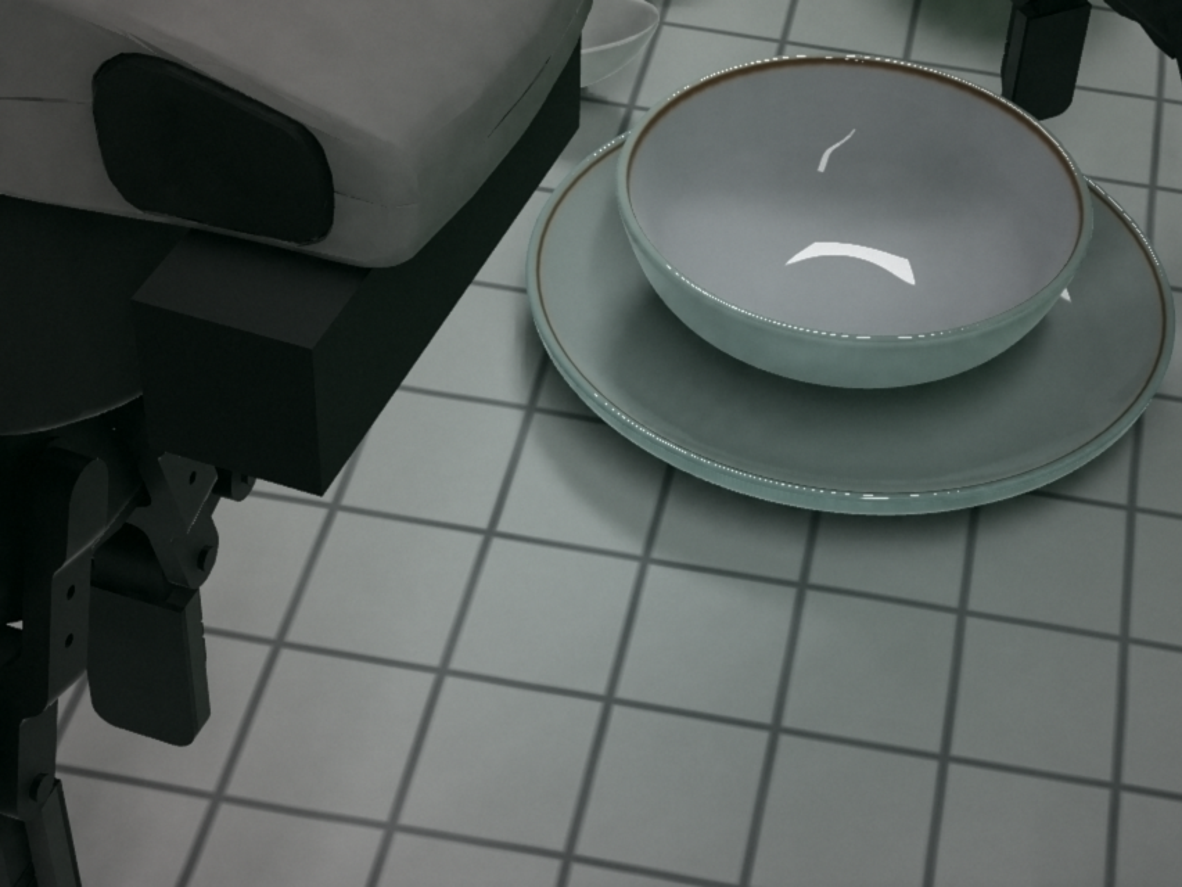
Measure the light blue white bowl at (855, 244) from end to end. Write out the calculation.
Actual size: about 12.3 cm
Opposite edges: (622, 220), (1093, 220)
Size in pixels = 1093 - 622 = 471 px
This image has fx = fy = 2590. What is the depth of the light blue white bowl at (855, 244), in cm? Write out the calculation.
Depth = focal length * actual size / size in pixels = 2590 * 12.3 / 471 = 67.6 cm
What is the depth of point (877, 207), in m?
0.72
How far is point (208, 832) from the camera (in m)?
0.56
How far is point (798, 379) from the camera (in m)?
0.65
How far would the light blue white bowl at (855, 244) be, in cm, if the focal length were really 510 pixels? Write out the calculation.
Depth = focal length * actual size / size in pixels = 510 * 12.3 / 471 = 13.3 cm
